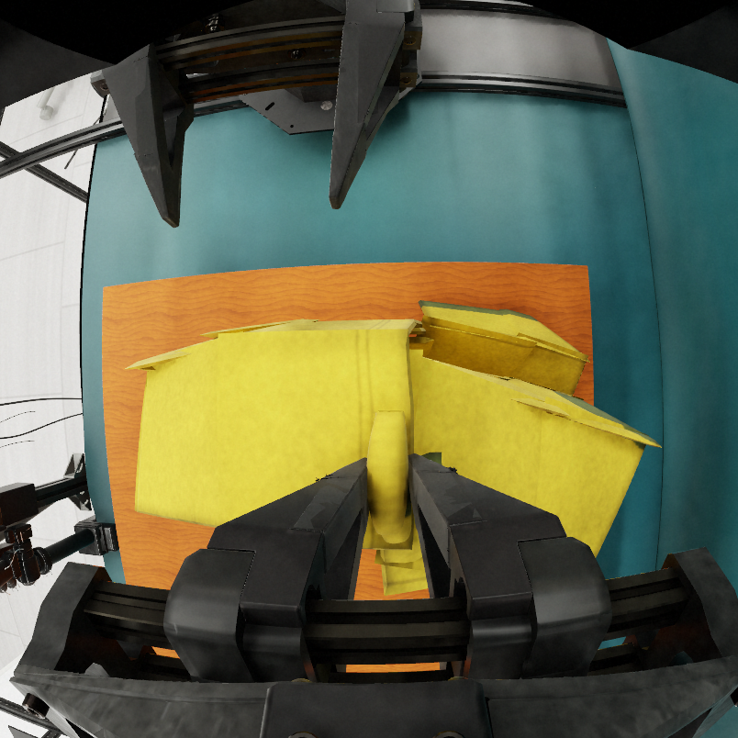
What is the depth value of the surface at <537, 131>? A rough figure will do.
0.47 m
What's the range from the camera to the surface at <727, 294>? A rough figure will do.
0.37 m
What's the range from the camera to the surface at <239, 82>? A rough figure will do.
0.19 m
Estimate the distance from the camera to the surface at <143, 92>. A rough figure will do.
0.15 m
